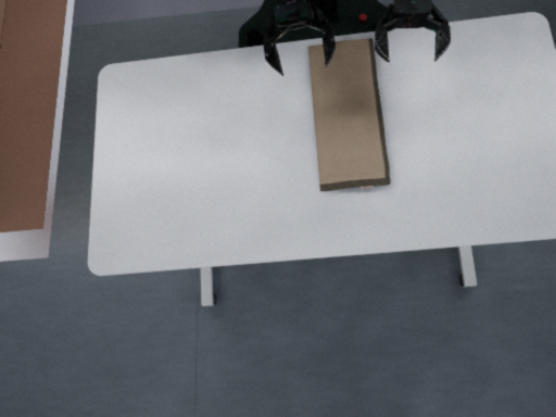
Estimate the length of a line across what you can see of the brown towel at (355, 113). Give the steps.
Real size ≈ 16.9 cm
Edges: (313, 117), (382, 111)
Apparent size = √((382 - 313)² + (117 - 111)²) = 69 px
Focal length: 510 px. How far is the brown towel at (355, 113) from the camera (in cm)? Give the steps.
Depth = focal length × real size / apparent size = 510 × 16.9 / 69 = 124.9 cm
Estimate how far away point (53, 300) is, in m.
2.059
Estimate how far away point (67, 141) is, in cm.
225.9
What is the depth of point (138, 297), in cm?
202.3
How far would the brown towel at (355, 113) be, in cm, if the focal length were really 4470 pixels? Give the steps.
Depth = focal length × real size / apparent size = 4470 × 16.9 / 69 = 1094.8 cm
